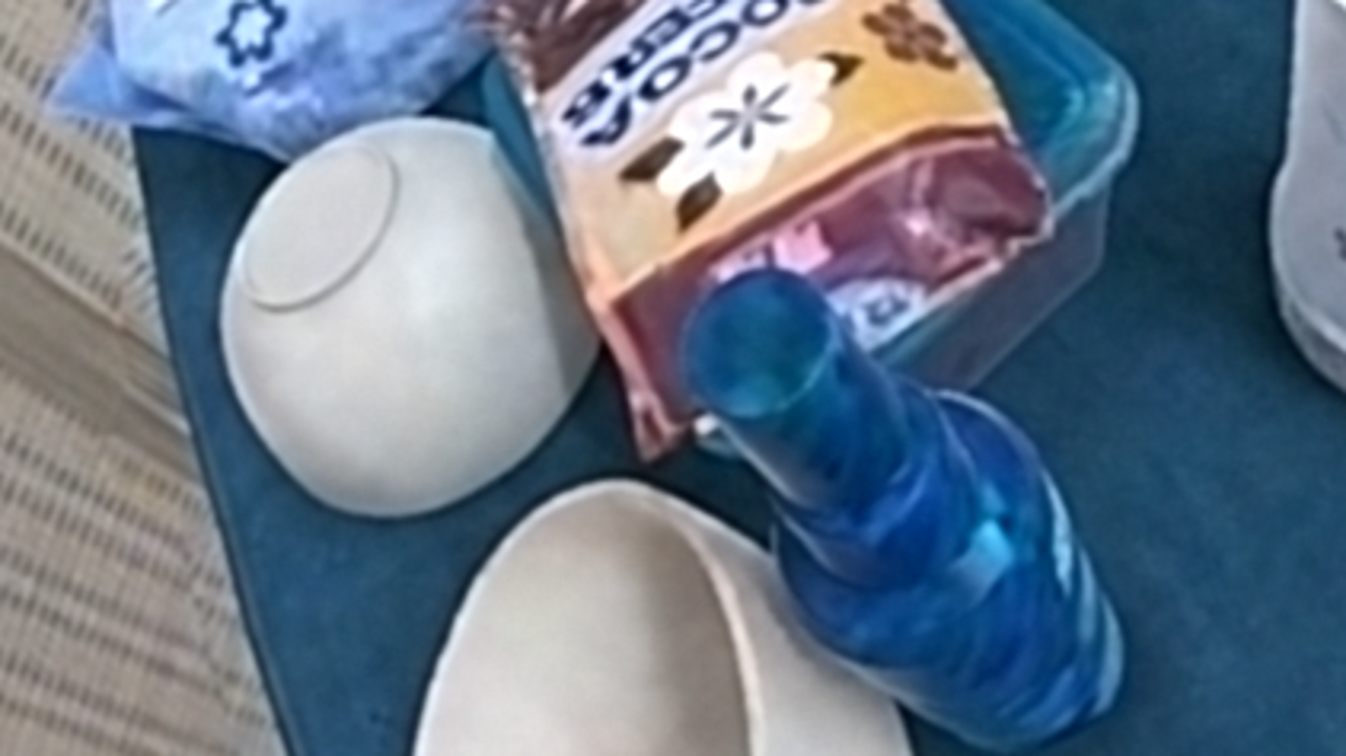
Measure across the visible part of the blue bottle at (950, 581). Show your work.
Actual size ~ 3.5 cm
Opposite edges: (855, 669), (1052, 488)
Size in the image = sqrt((1052 - 855)**2 + (669 - 488)**2) = 268 px
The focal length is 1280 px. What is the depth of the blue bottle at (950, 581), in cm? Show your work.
Distance from the camera = focal length * actual size / size in the image = 1280 * 3.5 / 268 = 16.7 cm
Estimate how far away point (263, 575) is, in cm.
34.0
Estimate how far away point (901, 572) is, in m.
0.15
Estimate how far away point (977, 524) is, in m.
0.16
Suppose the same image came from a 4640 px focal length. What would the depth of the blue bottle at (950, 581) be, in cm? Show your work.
Distance from the camera = focal length * actual size / size in the image = 4640 * 3.5 / 268 = 60.6 cm
